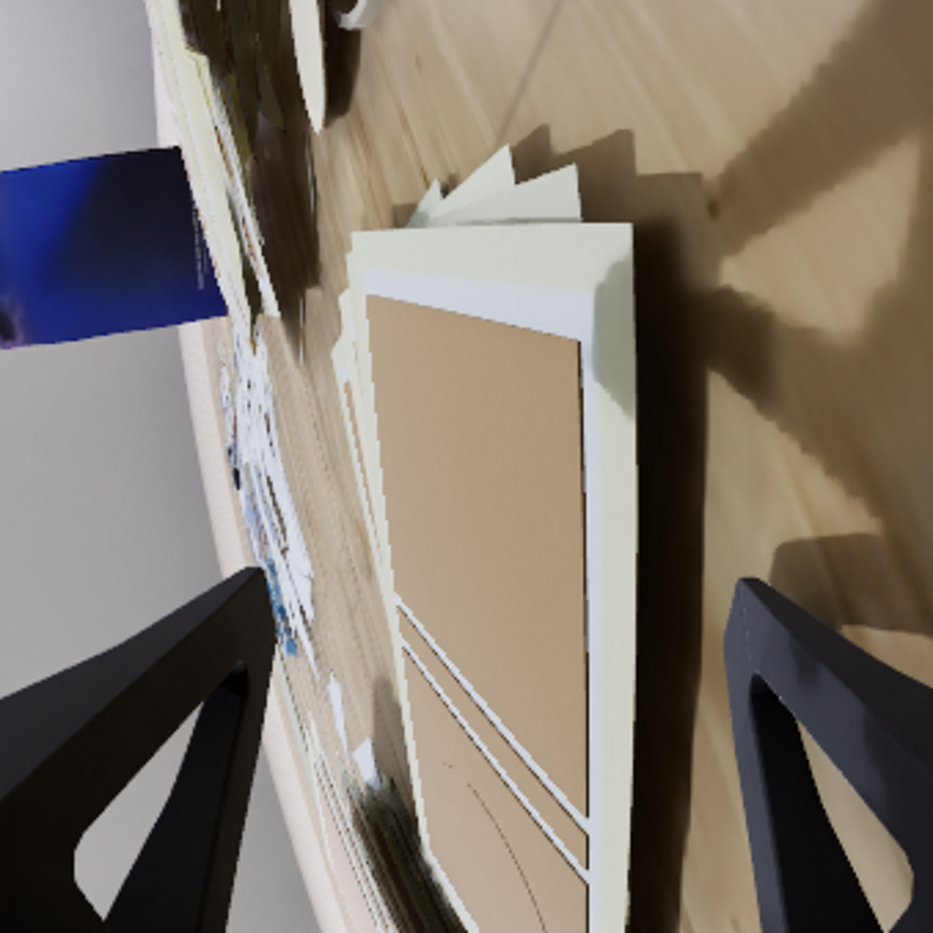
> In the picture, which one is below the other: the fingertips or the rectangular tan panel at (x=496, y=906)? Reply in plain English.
The rectangular tan panel at (x=496, y=906) appears below the fingertips in the picture.
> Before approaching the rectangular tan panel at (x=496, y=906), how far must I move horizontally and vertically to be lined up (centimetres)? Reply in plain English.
In the wrist camera view, aligning the jaws with the rectangular tan panel at (x=496, y=906) takes a move of 0.3 centimeters to the left and 16.7 centimeters down.
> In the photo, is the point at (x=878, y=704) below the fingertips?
Yes.
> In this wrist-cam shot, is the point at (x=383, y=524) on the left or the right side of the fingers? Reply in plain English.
With the gripper as reference, the point at (x=383, y=524) sits to the left.
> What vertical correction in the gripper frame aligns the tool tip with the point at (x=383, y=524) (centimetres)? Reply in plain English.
The gripper's vertical error to the point at (x=383, y=524), expressed in its own frame, is 8.0 centimeters down.
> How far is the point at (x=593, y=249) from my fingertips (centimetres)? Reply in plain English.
The distance from the fingertips to the point at (x=593, y=249) is 5.7 centimeters.
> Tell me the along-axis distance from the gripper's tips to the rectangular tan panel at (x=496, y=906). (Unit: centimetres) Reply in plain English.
Depth-wise, along the approach, the rectangular tan panel at (x=496, y=906) lies in front of the fingers by 3.8 centimeters.
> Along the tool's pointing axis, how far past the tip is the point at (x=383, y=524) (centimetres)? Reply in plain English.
The approach-axis offset between the TCP and the point at (x=383, y=524) is 13.3 centimeters.
